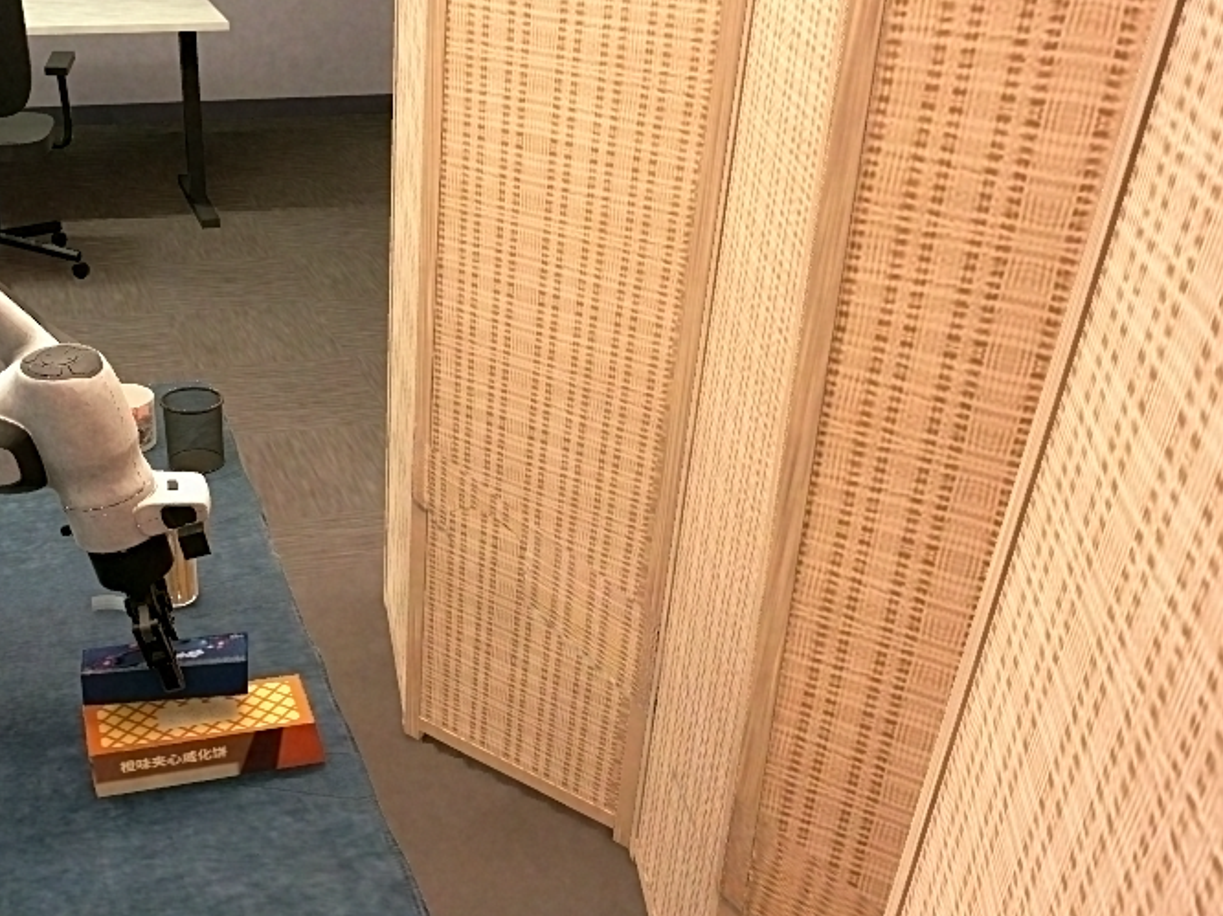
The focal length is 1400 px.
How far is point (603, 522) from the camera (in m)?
2.198
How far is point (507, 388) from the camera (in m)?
2.198
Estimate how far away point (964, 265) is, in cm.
132.3
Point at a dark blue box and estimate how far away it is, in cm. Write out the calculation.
Position in the image: (114, 674)
Edges: (80, 674), (247, 663)
Size in pixels = sqrt((247 - 80)^2 + (674 - 663)^2) = 167 px
Actual size: about 16.2 cm
Distance = focal length * actual size / size in pixels = 1400 * 16.2 / 167 = 135.8 cm
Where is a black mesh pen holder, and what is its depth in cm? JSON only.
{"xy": [190, 421], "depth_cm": 195.0}
